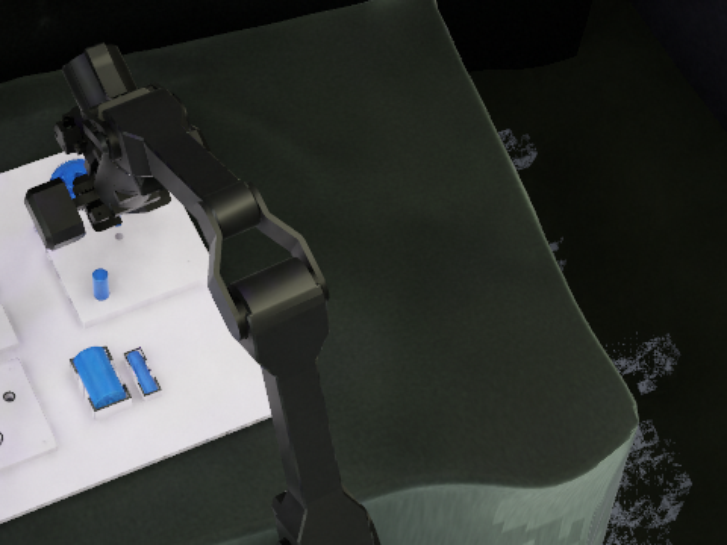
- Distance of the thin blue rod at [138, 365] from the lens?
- around 6.4 feet
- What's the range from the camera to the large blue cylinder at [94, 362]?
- around 6.4 feet
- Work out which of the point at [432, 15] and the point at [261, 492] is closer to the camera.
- the point at [261, 492]
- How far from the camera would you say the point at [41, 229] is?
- around 6.2 feet
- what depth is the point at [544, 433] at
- around 6.5 feet
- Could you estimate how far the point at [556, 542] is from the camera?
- around 7.1 feet
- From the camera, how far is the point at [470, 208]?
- around 7.0 feet
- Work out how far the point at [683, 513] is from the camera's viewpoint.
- around 9.1 feet
